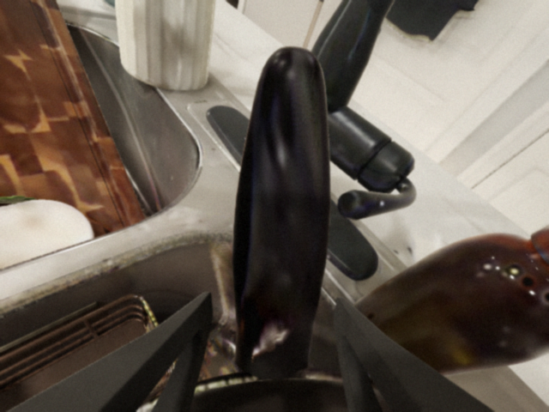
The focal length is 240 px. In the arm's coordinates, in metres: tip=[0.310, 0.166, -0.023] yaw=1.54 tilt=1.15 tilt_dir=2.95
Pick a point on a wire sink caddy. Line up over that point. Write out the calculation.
Wire sink caddy: at (41, 378)
Where the gripper would land: (255, 324)
Error right in the image ~ -0.123 m
Error up in the image ~ -0.019 m
Image right, in the arm's axes = (cos(yaw), sin(yaw)) = (cos(1.54), sin(1.54)) = (0.031, 1.000)
Image up, in the arm's axes = (-sin(yaw), cos(yaw)) = (-1.000, 0.031)
Move = error right * image right + error up * image up = -0.123 * (0.031, 1.000) + (-0.019) * (-1.000, 0.031) = (0.015, -0.124) m
Target = tip + move = (0.310, 0.166) + (0.015, -0.124) = (0.325, 0.042) m
Length of the move = sqrt(0.015**2 + (-0.124)**2) = 0.125 m
Already lined up (within 0.02 m)? 0.125 >= 0.02, so no
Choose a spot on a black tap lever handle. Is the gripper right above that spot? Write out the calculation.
Black tap lever handle: at (377, 178)
Where the gripper would land: (255, 324)
Error right in the image ~ 0.066 m
Error up in the image ~ 0.091 m
Image right, in the arm's axes = (cos(yaw), sin(yaw)) = (cos(1.54), sin(1.54)) = (0.031, 1.000)
Image up, in the arm's axes = (-sin(yaw), cos(yaw)) = (-1.000, 0.031)
Move = error right * image right + error up * image up = 0.066 * (0.031, 1.000) + 0.091 * (-1.000, 0.031) = (-0.089, 0.069) m
Target = tip + move = (0.310, 0.166) + (-0.089, 0.069) = (0.221, 0.235) m
Length of the move = sqrt((-0.089)**2 + 0.069**2) = 0.113 m
Lined up (within 0.02 m)? 0.113 >= 0.02, so no
